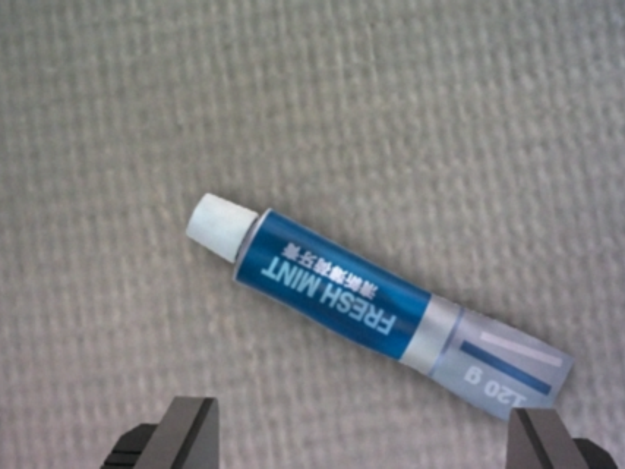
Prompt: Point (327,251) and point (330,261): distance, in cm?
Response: 0.5 cm

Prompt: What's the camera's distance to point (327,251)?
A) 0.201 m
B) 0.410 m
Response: B

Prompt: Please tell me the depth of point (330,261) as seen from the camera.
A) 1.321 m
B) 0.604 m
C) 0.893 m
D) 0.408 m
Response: D

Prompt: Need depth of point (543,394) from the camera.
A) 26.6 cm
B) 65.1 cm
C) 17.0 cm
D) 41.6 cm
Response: D

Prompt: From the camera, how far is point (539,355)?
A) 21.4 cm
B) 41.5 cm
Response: B

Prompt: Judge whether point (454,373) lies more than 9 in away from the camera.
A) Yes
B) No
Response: A

